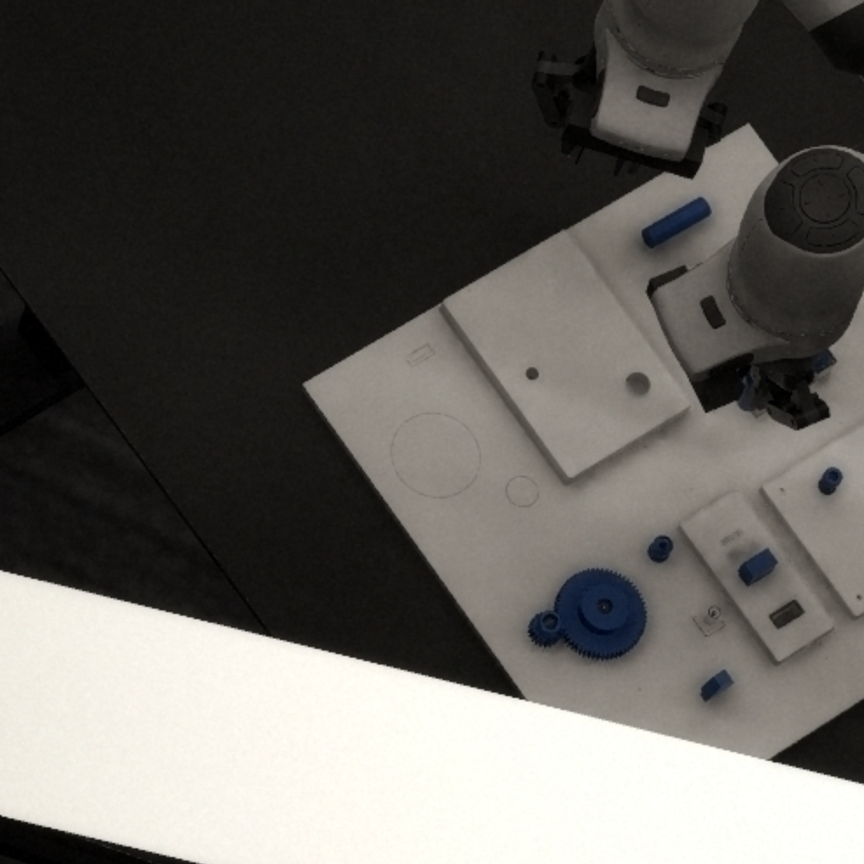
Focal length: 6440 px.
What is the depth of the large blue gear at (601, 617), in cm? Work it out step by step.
Real size ≈ 6.5 cm
Endpoints: (586, 570), (616, 659)
Size in pixels = √((616 - 586)² + (659 - 570)²) = 94 px
Depth = focal length · real size / size in pixels = 6440 · 6.5 / 94 = 445.3 cm
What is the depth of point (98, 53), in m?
4.372
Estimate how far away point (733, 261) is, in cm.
408.6
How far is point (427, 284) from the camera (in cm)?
437.6
